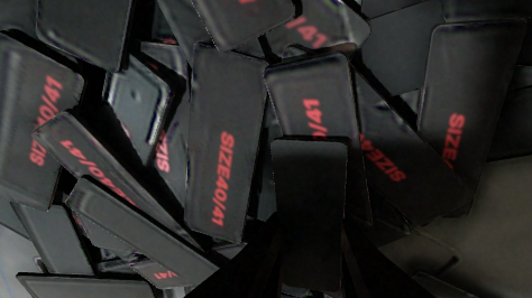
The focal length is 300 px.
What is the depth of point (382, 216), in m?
0.12
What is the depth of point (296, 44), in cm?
8.6
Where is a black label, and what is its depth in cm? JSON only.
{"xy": [315, 227], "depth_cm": 10.7}
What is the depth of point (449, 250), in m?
0.13
